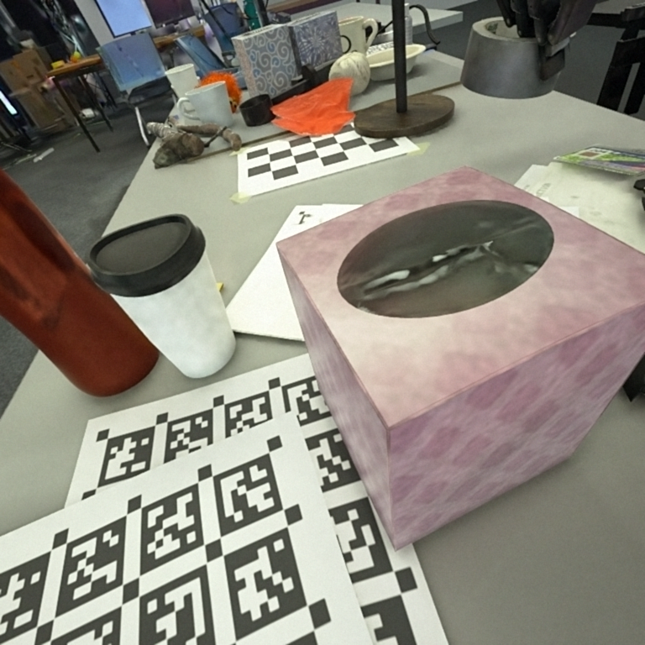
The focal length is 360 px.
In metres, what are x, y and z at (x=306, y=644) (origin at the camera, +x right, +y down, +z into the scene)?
(-0.007, 0.149, 0.165)

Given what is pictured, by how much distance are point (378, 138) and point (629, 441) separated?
0.540 metres

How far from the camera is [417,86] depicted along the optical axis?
0.730m

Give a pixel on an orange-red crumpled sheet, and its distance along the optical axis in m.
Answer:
[326, 108], 0.687 m

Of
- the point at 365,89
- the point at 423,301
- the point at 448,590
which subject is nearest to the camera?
the point at 423,301

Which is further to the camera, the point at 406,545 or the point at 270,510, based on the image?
the point at 270,510

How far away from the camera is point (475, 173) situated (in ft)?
0.598

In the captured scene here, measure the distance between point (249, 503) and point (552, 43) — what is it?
448 millimetres

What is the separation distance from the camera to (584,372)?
0.412ft

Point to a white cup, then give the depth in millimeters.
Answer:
(169, 322), 241 millimeters

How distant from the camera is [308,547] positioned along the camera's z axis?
193 millimetres

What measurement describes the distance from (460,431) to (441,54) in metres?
1.101

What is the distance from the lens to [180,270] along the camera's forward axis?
0.737ft

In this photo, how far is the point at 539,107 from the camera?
550mm

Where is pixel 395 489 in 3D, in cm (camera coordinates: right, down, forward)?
(2.6, 5.9, 12.7)

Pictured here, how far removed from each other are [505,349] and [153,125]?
1.019m

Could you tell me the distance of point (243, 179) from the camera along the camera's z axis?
583mm

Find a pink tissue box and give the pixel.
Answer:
[426,295]

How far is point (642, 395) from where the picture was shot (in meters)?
0.217

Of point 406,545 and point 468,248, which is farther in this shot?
point 406,545
